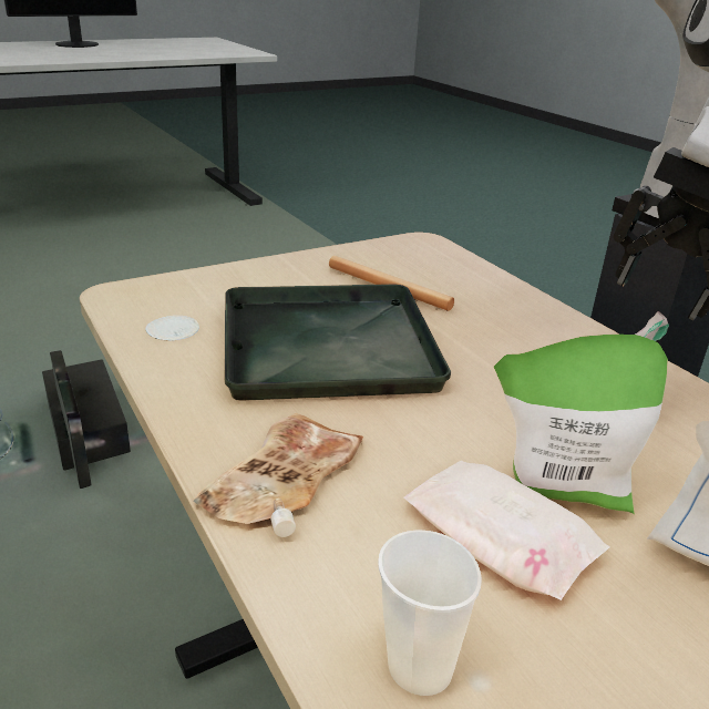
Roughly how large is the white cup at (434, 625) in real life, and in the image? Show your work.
Physical span ≈ 11.9 cm
Edges: (425, 530), (441, 691)
Apparent span = sqrt((441 - 425)^2 + (691 - 530)^2) = 162 px
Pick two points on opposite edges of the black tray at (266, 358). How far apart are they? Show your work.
Physical span ≈ 28.9 cm
Edges: (224, 344), (434, 338)
Apparent span = sqrt((434 - 224)^2 + (344 - 338)^2) = 210 px
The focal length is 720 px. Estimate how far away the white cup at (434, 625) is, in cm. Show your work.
Distance from the camera = focal length * physical span / apparent span = 720 * 11.9 / 162 = 52.9 cm
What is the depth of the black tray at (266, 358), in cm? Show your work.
Distance from the camera = focal length * physical span / apparent span = 720 * 28.9 / 210 = 99.1 cm
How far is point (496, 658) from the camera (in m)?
0.581
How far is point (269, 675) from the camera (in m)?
1.374
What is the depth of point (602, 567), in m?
0.671
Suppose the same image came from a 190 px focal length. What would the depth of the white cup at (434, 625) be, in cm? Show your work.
Distance from the camera = focal length * physical span / apparent span = 190 * 11.9 / 162 = 14.0 cm
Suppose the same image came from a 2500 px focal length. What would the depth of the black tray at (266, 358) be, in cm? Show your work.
Distance from the camera = focal length * physical span / apparent span = 2500 * 28.9 / 210 = 344.0 cm
